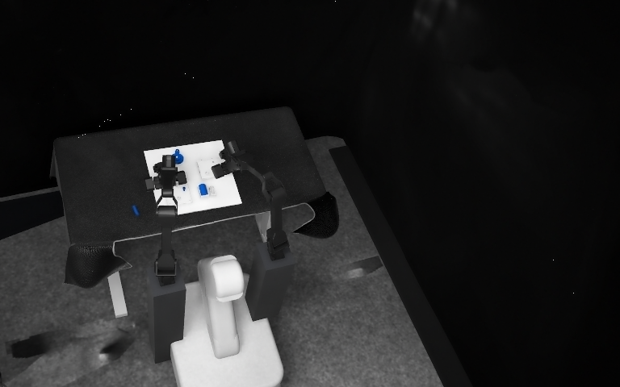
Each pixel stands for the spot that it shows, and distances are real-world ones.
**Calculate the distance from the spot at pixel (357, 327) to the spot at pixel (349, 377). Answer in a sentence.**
The straight-line distance between the spot at pixel (357, 327) and the spot at pixel (349, 377) is 1.0 feet.

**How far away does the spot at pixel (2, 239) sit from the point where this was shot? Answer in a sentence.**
The range from the camera to the spot at pixel (2, 239) is 12.2 feet.

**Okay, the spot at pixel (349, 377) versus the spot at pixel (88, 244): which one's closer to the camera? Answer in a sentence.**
The nearer to the camera, of the spot at pixel (349, 377) and the spot at pixel (88, 244), is the spot at pixel (88, 244).

